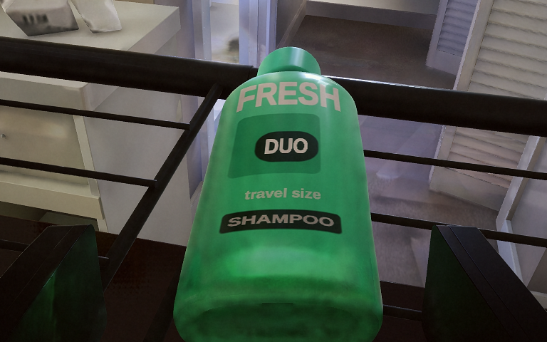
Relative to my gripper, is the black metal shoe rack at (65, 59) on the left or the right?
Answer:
left
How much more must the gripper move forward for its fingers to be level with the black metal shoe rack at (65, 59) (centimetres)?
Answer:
12.2 cm
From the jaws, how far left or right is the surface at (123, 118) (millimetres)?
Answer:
left 47 mm
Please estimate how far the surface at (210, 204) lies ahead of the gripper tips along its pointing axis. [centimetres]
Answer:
1.6 cm
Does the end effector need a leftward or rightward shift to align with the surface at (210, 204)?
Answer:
left
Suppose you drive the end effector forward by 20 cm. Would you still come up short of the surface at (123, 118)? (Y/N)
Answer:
N
